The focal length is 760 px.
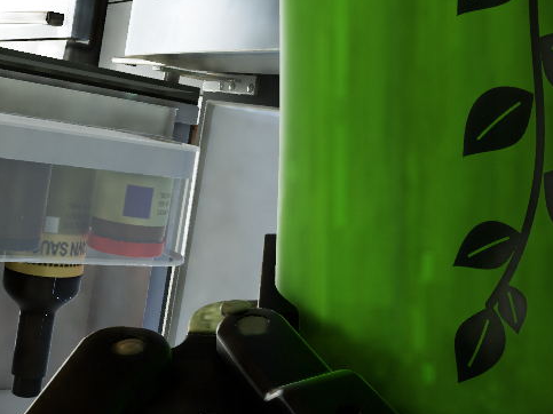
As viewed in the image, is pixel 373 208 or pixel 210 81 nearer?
pixel 373 208

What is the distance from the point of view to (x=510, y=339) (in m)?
0.110

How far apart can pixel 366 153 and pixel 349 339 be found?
0.094ft

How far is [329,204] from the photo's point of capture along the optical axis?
0.121 metres

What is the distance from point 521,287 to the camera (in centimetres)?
11.0

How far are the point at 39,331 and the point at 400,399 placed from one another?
23.02 inches

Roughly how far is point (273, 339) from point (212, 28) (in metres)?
0.486

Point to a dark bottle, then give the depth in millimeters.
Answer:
(32, 360), 648 millimeters

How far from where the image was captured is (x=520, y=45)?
0.109 metres

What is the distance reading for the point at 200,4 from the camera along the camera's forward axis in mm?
596

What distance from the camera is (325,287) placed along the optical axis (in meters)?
0.122

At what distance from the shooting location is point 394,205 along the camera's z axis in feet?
0.367

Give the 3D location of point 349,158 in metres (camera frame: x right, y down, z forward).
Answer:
(0.011, -0.008, 0.117)

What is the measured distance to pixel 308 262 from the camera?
0.126 m

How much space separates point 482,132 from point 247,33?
0.430 m

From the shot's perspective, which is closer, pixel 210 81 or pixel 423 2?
pixel 423 2

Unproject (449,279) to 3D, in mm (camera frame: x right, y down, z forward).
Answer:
(25, 10, 109)
